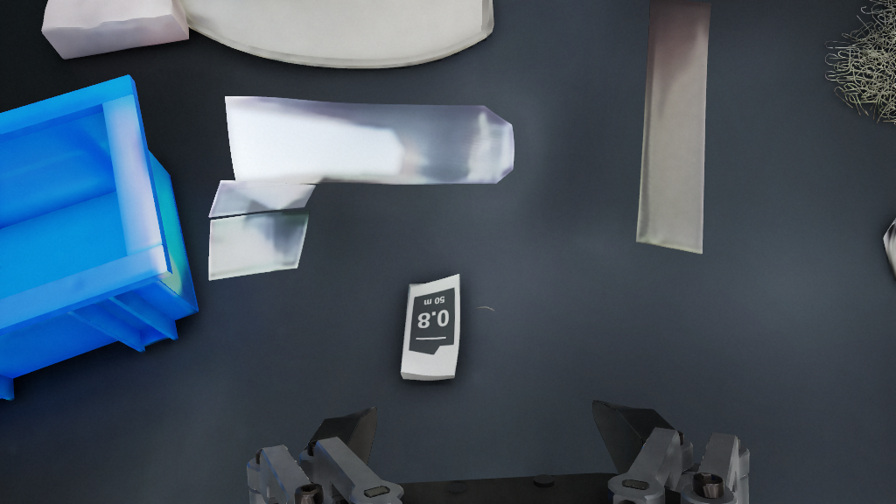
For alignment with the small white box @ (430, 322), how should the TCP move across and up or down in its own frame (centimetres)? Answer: left 2.5 centimeters, then up 1.9 centimeters
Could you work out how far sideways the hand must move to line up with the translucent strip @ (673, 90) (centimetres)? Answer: right 13.5 centimeters
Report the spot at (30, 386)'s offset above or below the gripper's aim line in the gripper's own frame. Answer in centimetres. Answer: down 1.8 centimeters
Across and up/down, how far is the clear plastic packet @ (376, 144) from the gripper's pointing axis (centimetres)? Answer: left 6.3 centimeters, then up 12.4 centimeters
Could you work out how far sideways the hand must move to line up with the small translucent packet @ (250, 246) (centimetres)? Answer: left 13.5 centimeters
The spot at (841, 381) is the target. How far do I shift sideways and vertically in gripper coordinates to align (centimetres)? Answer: right 19.3 centimeters, then down 1.2 centimeters
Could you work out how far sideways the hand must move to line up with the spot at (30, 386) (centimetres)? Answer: left 24.6 centimeters
